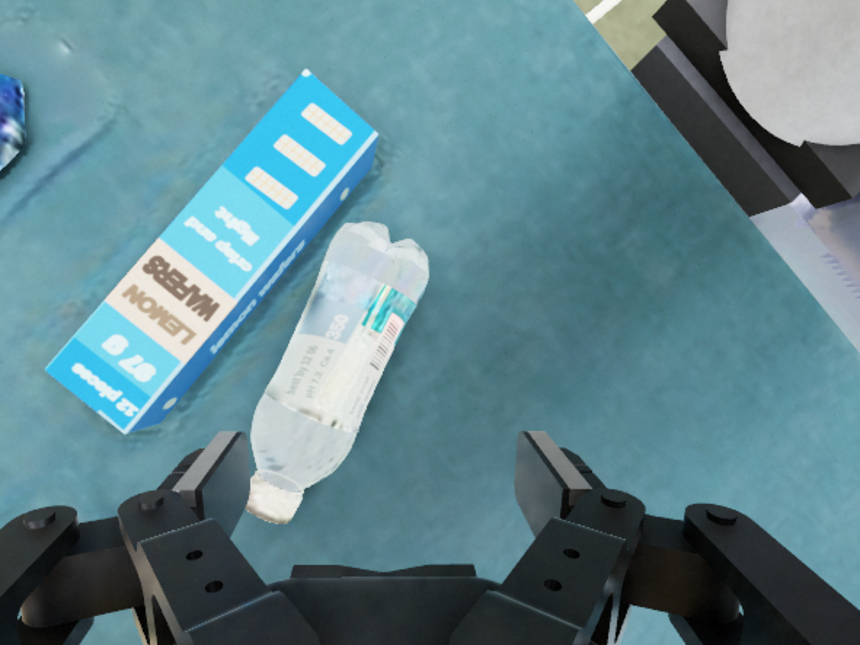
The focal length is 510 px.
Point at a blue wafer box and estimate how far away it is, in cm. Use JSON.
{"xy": [288, 172], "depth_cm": 27.0}
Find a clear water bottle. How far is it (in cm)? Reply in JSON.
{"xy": [285, 447], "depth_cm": 26.5}
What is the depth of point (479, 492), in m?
0.332
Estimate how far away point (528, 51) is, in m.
0.328
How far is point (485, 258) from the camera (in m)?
0.328
